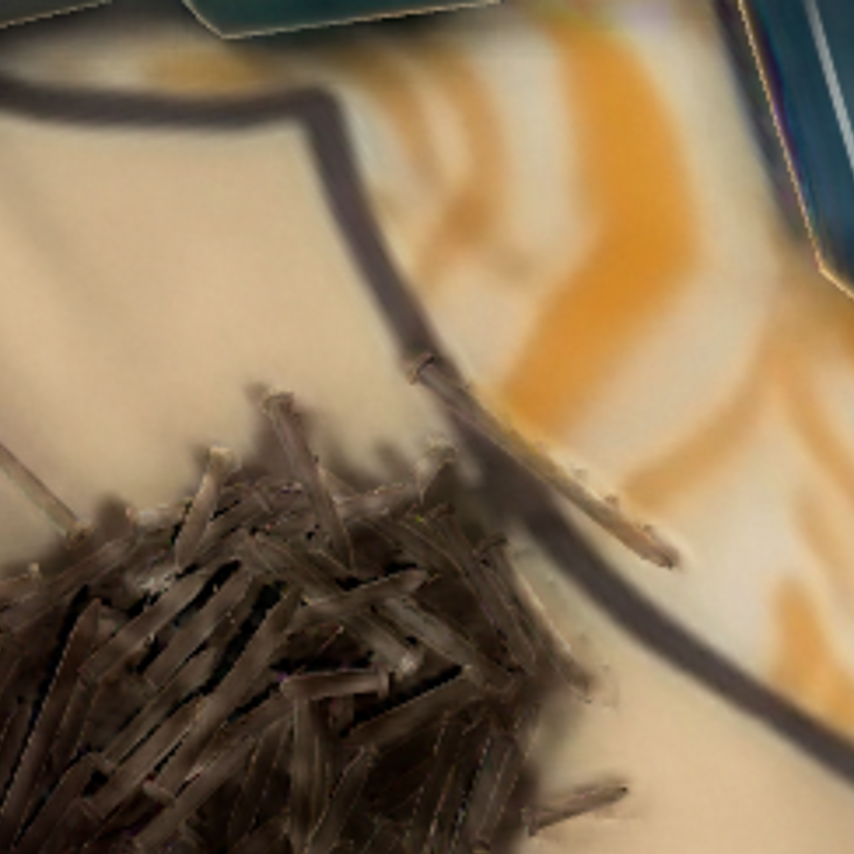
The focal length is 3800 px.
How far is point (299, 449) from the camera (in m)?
0.357
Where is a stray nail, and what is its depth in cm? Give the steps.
Position in the image: (579, 495)
Opposite edges: (413, 363), (661, 566)
Size in pixels = sqrt((661 - 413)^2 + (566 - 363)^2) = 320 px
True size: about 3.1 cm
Depth = focal length * true size / size in pixels = 3800 * 3.1 / 320 = 36.8 cm
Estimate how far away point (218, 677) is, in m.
0.349
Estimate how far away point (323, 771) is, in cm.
34.6
